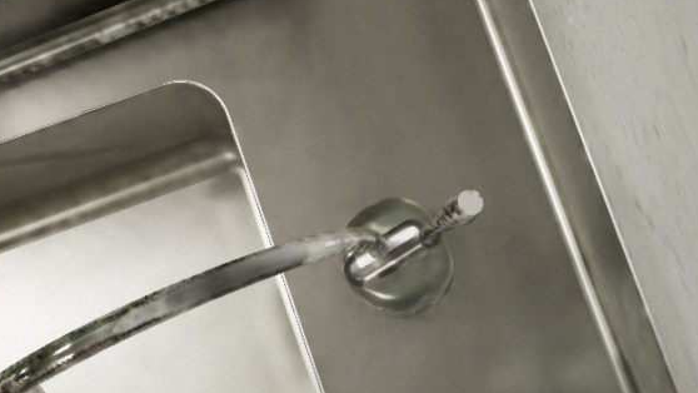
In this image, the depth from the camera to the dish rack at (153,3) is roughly 58.6 cm.
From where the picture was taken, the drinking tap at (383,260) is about 49.5 cm away.
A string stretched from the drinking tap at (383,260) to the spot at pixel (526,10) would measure 11.6 cm.
